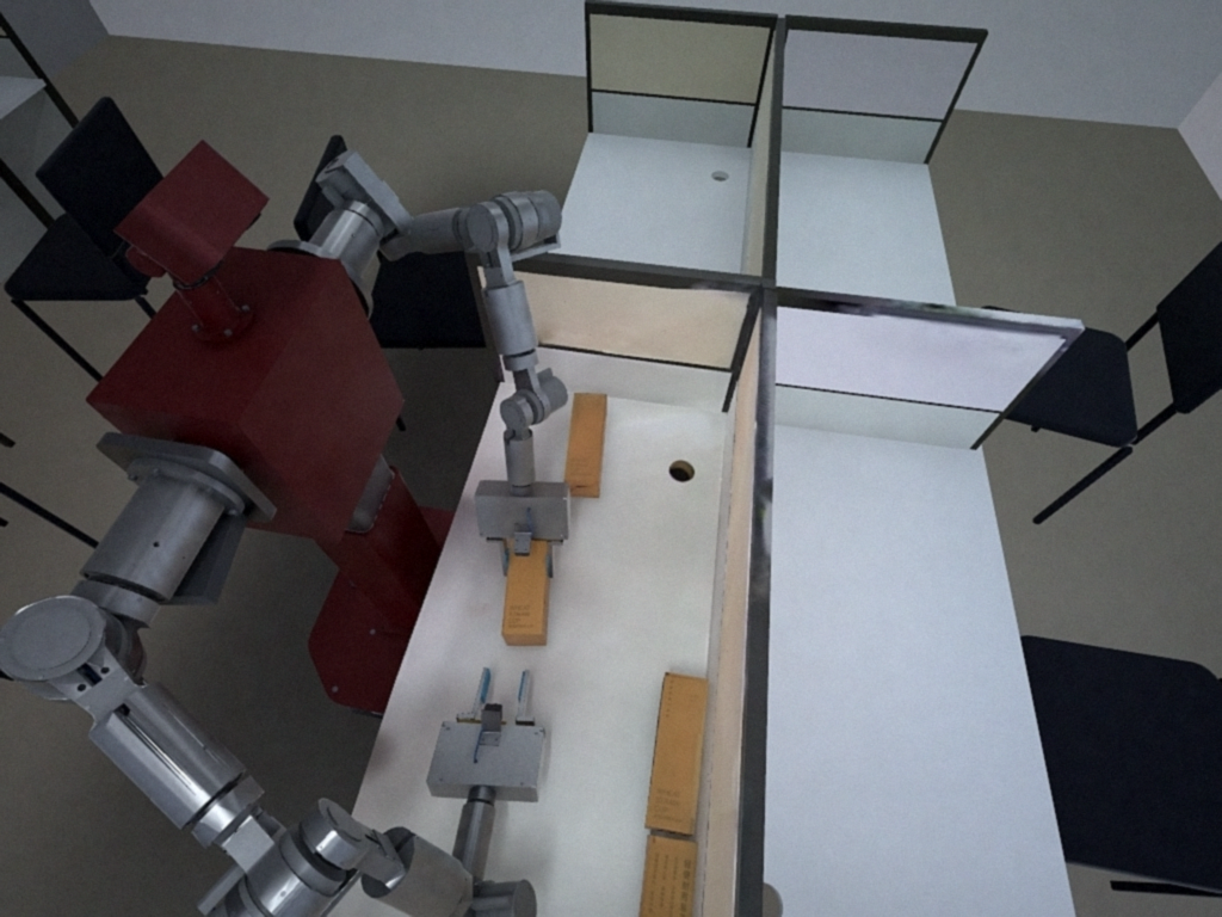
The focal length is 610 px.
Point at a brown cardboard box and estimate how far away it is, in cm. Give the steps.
Pixel: (661, 881)
Endpoints: (643, 875), (694, 881)
Apparent span = sqrt((694 - 643)**2 + (881 - 875)**2) = 51 px
Real span ~ 6.7 cm
Depth = focal length * real span / apparent span = 610 * 6.7 / 51 = 80.1 cm
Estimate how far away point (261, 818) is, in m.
0.543
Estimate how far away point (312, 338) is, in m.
0.736
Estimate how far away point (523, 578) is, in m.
1.017
